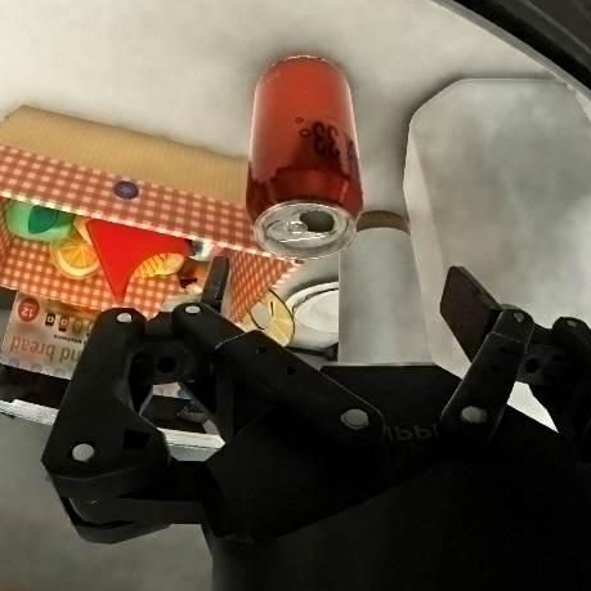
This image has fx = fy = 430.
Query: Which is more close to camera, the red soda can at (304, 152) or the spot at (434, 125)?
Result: the red soda can at (304, 152)
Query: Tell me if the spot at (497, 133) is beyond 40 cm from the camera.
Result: no
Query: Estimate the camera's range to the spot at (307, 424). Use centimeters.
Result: The camera is 8.1 cm from the spot at (307, 424).
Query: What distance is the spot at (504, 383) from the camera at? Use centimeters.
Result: Its depth is about 8.9 cm.
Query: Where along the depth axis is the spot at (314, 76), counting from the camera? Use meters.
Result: The depth is 0.231 m.
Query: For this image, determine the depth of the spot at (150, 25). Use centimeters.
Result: About 22.0 cm.
